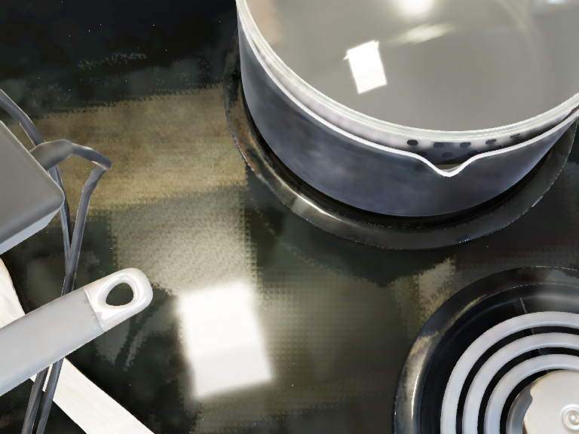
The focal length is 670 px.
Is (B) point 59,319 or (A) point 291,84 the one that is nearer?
(B) point 59,319

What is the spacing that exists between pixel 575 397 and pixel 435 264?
0.344ft

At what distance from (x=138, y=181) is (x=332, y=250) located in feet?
0.42

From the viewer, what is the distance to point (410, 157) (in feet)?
1.04

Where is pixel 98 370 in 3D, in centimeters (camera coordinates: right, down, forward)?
(-10.8, 8.6, 37.7)

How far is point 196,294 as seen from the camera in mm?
394

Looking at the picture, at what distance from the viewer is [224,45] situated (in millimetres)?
455

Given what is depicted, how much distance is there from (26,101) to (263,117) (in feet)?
0.55

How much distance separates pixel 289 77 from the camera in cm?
31.1

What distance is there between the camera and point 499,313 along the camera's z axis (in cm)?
40.4

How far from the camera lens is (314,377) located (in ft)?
1.25

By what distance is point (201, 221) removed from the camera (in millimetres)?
410

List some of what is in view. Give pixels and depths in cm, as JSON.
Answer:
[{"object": "pan", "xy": [28, 353], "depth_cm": 28.1}, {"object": "dark grey pot", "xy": [327, 156], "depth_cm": 34.7}]

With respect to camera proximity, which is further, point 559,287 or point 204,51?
point 204,51

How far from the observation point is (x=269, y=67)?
330mm

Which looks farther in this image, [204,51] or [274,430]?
[204,51]

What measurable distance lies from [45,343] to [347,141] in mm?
163

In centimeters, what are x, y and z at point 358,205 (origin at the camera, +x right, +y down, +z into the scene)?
(4.0, -0.7, 38.5)
